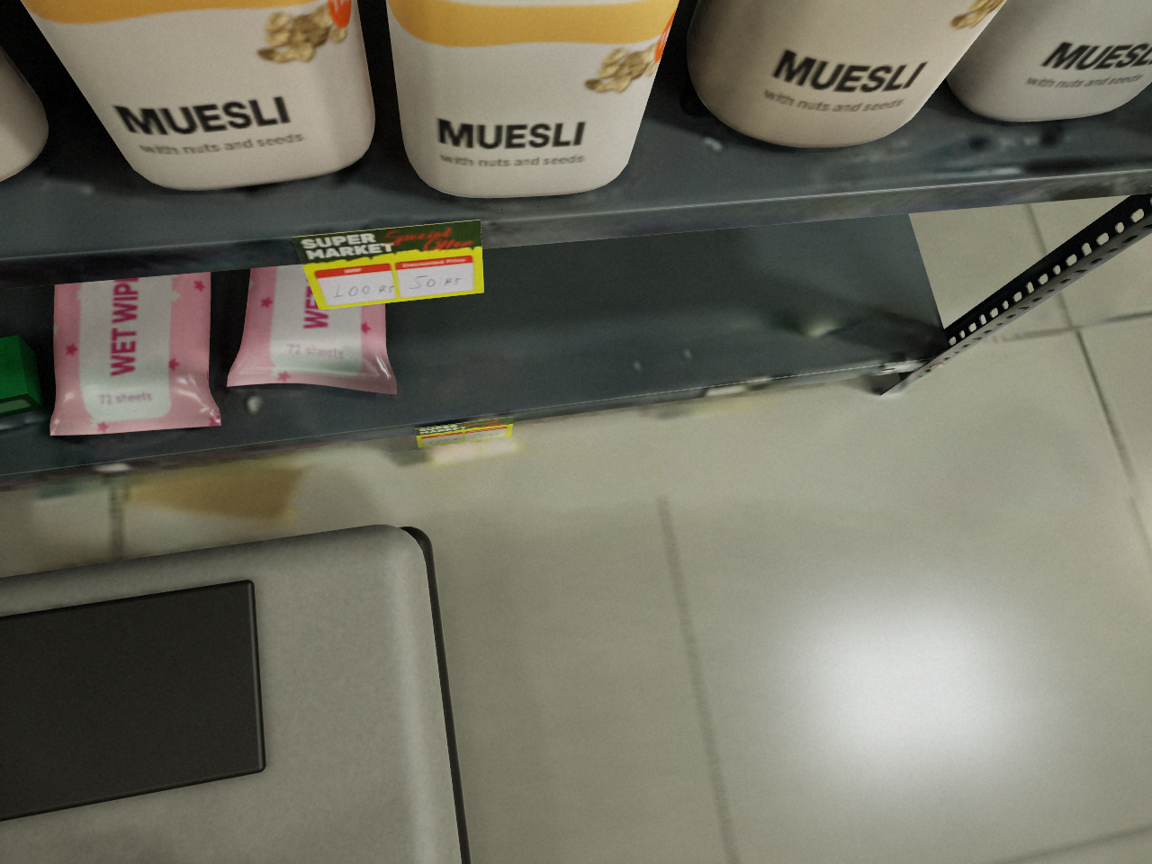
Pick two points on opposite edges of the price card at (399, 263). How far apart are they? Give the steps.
True span ≈ 10.2 cm
Edges: (305, 273), (482, 256)
Span in pixels = √((482 − 305)² + (273 − 256)²) = 178 px
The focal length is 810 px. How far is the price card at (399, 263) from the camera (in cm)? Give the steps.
Depth = focal length × true span ÷ span in pixels = 810 × 10.2 ÷ 178 = 46.4 cm
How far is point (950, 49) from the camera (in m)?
0.431
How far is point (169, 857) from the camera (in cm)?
60.9
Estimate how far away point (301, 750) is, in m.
0.641
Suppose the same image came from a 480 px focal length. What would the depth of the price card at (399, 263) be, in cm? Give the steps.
Depth = focal length × true span ÷ span in pixels = 480 × 10.2 ÷ 178 = 27.5 cm
